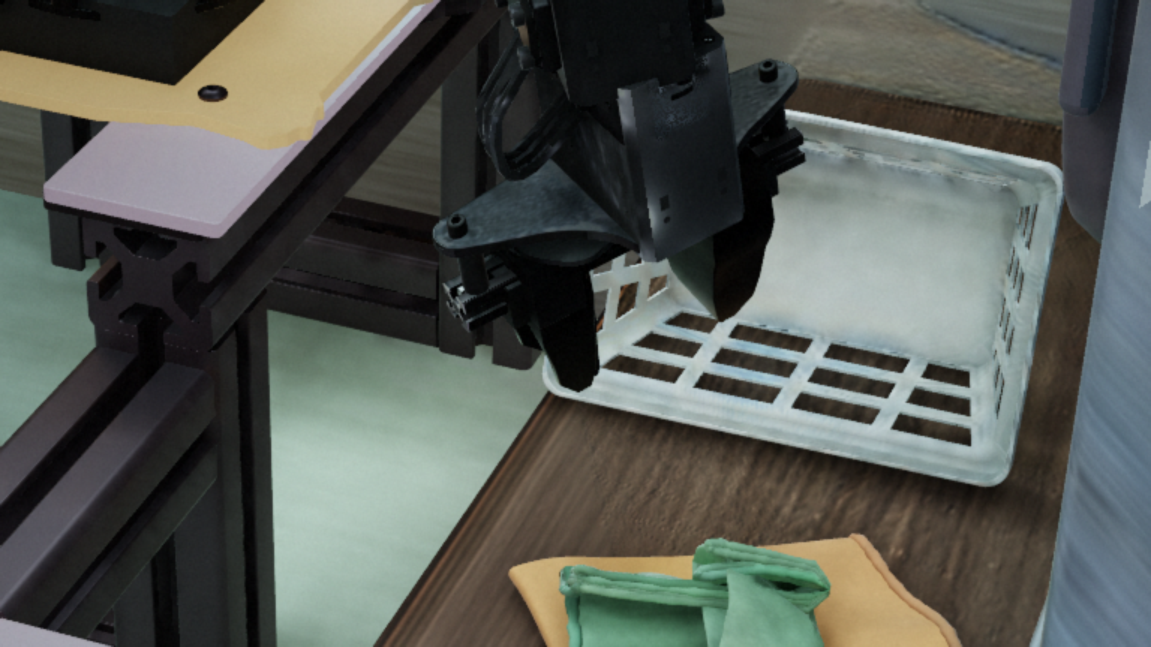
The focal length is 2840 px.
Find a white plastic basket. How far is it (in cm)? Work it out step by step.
Position in the image: (895, 237)
Edge pixels: (772, 441), (840, 119)
Apparent size = √((840 − 772)² + (441 − 119)²) = 329 px
Actual size ≈ 10.1 cm
Distance from the camera = focal length × actual size / apparent size = 2840 × 10.1 / 329 = 87.2 cm
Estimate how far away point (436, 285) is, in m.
1.127
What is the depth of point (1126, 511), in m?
0.642
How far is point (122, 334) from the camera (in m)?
0.829
